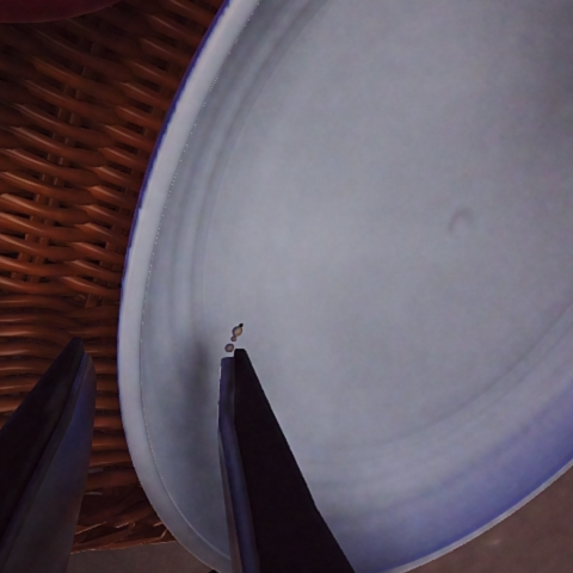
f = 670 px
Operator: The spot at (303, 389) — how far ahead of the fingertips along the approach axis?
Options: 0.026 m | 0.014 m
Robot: 0.026 m
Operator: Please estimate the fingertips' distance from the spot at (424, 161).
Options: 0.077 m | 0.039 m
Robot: 0.077 m
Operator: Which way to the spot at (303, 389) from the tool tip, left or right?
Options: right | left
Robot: right
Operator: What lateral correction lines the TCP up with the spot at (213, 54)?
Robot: 0.011 m to the right
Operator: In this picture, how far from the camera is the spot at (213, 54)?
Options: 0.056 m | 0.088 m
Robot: 0.088 m
